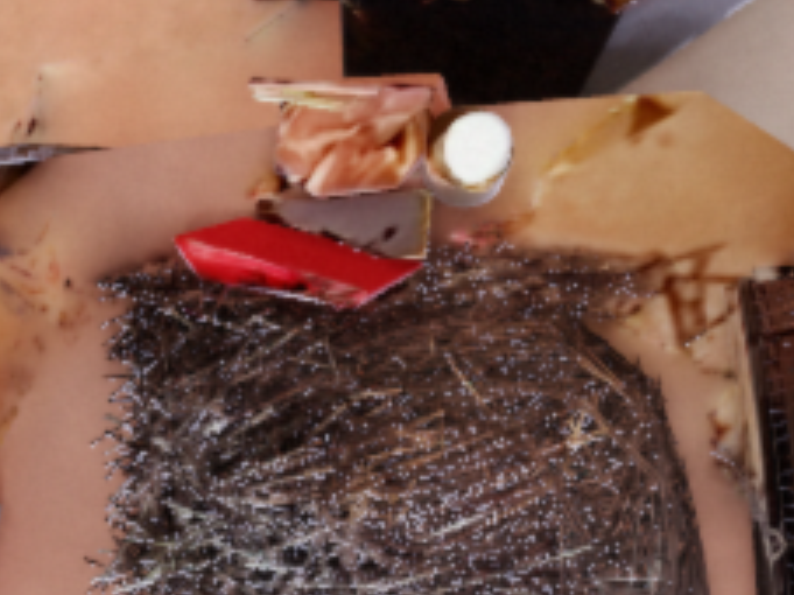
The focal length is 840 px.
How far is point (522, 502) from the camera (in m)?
0.749
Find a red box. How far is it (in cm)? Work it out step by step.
Location: (278, 271)
Edges: (175, 238), (398, 283)
Size in the image = √((398 − 175)² + (283 − 238)²) = 227 px
Real size ≈ 23.2 cm
Distance from the camera = focal length × real size / size in the image = 840 × 23.2 / 227 = 85.9 cm
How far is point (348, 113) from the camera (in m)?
0.887
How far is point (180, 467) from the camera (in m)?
0.717
